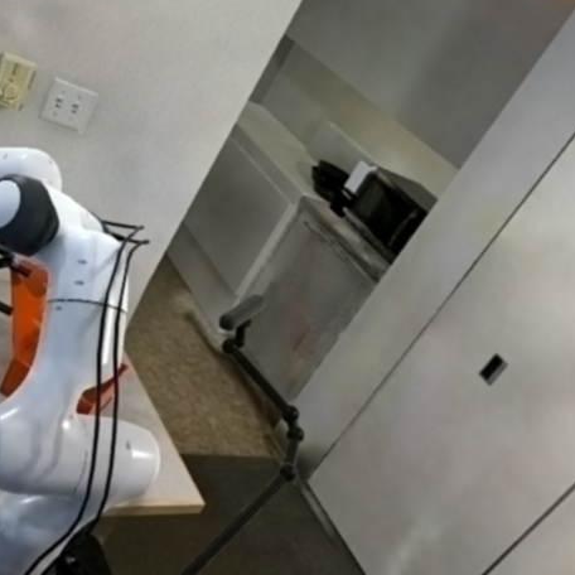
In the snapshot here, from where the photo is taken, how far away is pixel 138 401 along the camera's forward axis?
176.5 cm

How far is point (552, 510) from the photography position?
2451 millimetres

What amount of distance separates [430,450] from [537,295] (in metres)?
0.69

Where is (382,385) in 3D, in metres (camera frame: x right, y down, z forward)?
(0.384, 0.400, 3.039)

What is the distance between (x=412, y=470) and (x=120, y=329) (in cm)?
212.0

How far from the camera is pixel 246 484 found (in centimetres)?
301.6

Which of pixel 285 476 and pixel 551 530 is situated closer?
pixel 285 476

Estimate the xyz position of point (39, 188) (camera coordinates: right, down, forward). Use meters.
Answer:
(-0.331, -0.132, 0.971)

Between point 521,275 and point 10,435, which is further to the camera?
point 521,275

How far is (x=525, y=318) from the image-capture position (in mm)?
2649

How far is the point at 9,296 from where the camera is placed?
183.5 cm

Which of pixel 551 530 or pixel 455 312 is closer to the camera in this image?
pixel 551 530

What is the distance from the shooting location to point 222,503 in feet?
9.29

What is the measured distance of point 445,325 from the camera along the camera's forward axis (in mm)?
2876

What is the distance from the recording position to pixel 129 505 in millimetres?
1456

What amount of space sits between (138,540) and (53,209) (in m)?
1.76

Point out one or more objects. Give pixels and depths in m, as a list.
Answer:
- closet door (439, 508): 2.745 m

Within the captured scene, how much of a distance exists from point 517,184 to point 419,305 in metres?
0.57
